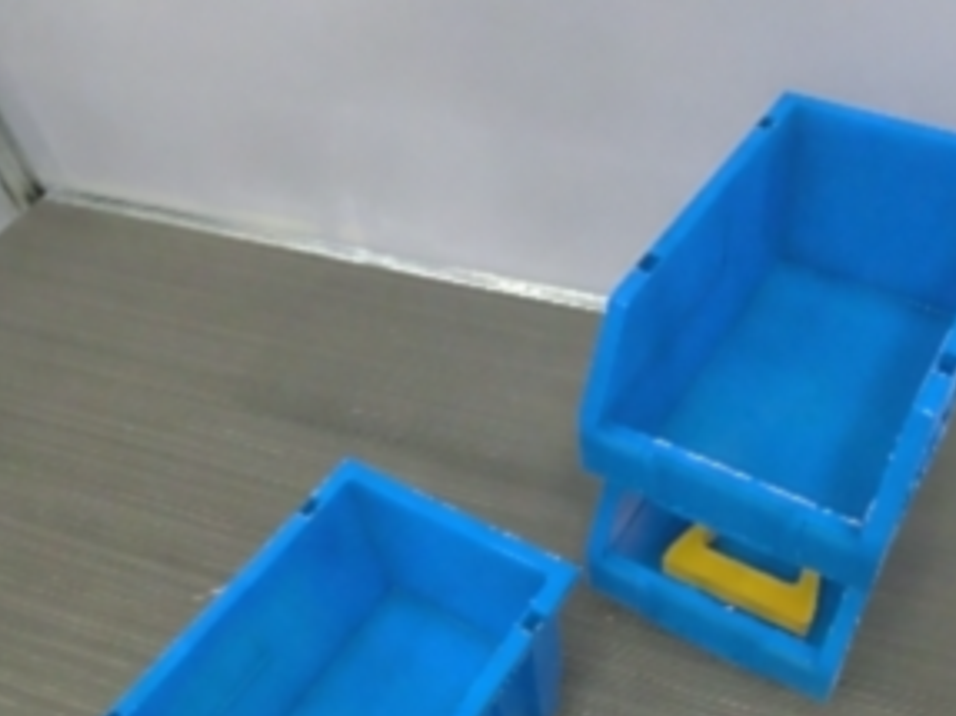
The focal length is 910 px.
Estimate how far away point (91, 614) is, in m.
0.582
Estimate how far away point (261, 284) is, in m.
0.788
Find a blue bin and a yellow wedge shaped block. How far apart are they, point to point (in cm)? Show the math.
Blue bin: at (428, 637), depth ≈ 55.6 cm
Yellow wedge shaped block: at (791, 607), depth ≈ 53.9 cm
Gap in the image plane ≈ 21.8 cm
Depth gap = 55.6 − 53.9 = 1.7 cm
Straight-line distance = √(gap in the image plane² + depth gap²) = √(21.8² + 1.7²) = 21.9 cm
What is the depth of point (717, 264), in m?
0.500
